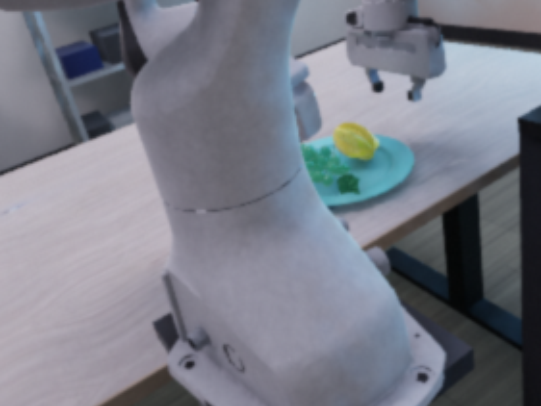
Q1. Depth reading at the yellow star fruit at [353, 143]? Use m.
A1. 0.90 m.

Q2. how much behind pixel [195, 358] is the green grapes at [351, 183]
Use m.
A2. 0.40 m.

Q3. distance from camera to pixel [2, 316]? Use m.
A3. 0.78 m.

Q4. nearer the camera? pixel [135, 133] or pixel [488, 220]
A4. Pixel [135, 133].

Q5. Of the two, pixel [516, 260] and pixel [118, 137], which is closest to the camera?
A5. Pixel [118, 137].

Q6. Find the real distance, not the image one, between pixel [118, 137] and the yellow star fruit at [353, 143]. Use m.
A6. 0.65 m.

